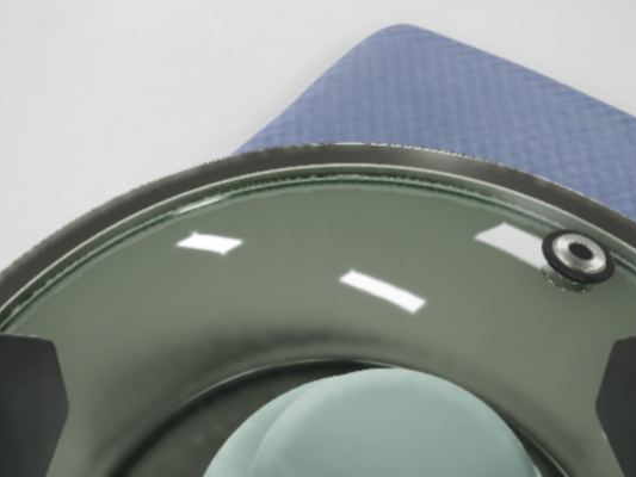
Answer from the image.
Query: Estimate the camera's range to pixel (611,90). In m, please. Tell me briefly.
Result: Relative to the camera, pixel (611,90) sits at a depth of 0.322m.
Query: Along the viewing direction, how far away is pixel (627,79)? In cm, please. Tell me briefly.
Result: In camera coordinates, pixel (627,79) has a depth of 32.6cm.
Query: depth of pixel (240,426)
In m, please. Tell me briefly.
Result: Looking through the camera, pixel (240,426) is about 0.103m away.
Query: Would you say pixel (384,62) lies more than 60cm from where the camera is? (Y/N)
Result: N
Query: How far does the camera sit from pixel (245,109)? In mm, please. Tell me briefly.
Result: Measured from the camera, pixel (245,109) is 312mm away.
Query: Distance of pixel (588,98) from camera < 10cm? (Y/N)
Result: N
